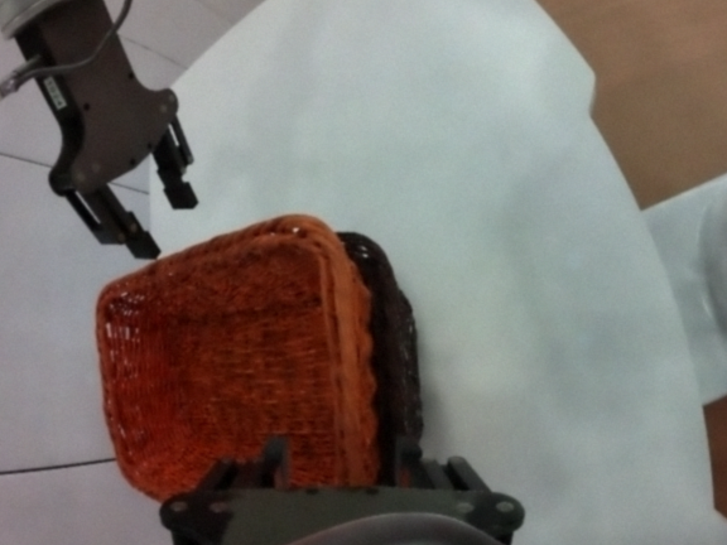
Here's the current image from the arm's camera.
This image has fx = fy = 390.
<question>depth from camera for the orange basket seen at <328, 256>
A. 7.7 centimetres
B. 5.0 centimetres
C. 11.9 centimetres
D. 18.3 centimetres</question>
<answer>D. 18.3 centimetres</answer>
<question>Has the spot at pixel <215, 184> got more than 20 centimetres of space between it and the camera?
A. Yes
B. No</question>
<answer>A. Yes</answer>
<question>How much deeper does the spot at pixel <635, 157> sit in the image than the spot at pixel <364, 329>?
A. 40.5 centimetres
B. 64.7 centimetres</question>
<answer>B. 64.7 centimetres</answer>
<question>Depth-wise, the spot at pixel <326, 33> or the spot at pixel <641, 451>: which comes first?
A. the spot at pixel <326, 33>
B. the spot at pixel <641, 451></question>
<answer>B. the spot at pixel <641, 451></answer>
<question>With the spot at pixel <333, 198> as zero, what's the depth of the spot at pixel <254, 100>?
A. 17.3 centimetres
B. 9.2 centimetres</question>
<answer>B. 9.2 centimetres</answer>
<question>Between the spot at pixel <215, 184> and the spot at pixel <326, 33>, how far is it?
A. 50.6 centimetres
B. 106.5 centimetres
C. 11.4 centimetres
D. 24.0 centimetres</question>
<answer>D. 24.0 centimetres</answer>
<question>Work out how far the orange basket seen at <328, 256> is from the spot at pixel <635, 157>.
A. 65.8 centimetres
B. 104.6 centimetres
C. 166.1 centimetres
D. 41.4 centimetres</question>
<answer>B. 104.6 centimetres</answer>
